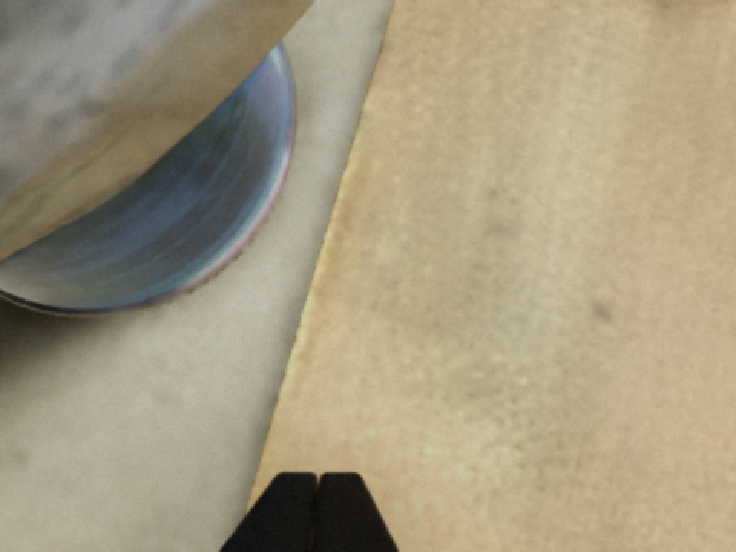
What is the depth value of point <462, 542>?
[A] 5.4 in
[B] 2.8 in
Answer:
[A]
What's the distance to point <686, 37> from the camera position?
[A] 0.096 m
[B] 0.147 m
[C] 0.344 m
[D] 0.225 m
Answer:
[B]
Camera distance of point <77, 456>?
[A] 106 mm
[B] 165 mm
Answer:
[B]
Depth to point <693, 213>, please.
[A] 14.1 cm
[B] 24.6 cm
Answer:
[A]
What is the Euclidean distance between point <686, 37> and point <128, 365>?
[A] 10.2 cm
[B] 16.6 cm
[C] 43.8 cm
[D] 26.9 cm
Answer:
[A]
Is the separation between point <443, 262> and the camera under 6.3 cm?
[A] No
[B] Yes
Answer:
[A]
